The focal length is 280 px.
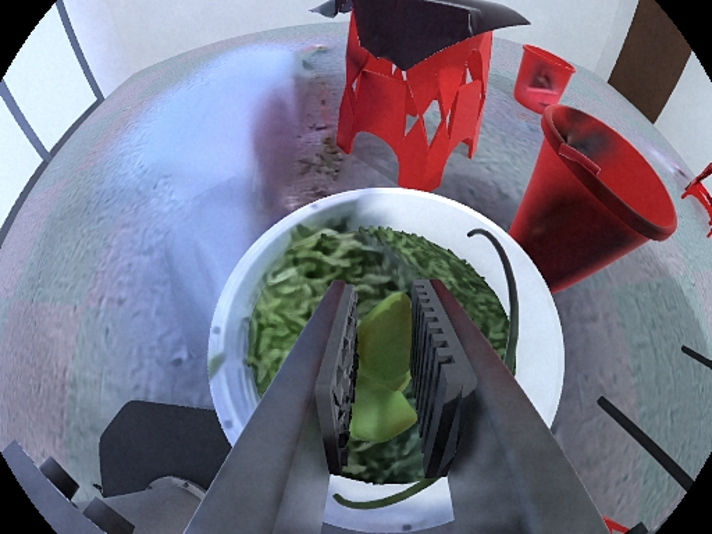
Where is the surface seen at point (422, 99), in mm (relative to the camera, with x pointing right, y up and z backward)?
(138, 351, -494)

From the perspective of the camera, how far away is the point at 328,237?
376mm

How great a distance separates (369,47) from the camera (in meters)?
0.43

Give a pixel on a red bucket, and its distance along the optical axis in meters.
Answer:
[551,75], 0.794 meters

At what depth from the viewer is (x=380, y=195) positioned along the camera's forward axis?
0.36m

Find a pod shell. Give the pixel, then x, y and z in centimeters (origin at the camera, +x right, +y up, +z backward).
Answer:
(376,338), at (0.5, -1.7, -6.6)

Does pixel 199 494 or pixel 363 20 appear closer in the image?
pixel 199 494

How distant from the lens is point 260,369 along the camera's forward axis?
0.987ft

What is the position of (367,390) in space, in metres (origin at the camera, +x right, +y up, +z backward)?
(0.003, -0.034, -0.072)

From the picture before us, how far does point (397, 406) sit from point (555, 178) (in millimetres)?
423

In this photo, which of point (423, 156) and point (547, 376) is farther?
point (423, 156)

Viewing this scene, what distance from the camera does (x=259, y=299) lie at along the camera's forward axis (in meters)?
0.33

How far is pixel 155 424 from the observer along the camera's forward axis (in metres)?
0.38

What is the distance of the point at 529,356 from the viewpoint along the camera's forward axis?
282 mm

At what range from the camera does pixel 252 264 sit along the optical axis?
0.31 metres

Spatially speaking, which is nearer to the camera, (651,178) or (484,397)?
(484,397)

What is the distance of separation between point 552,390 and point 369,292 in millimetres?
241

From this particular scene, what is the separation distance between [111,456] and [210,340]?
1.676ft

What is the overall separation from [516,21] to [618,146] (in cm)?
31.9
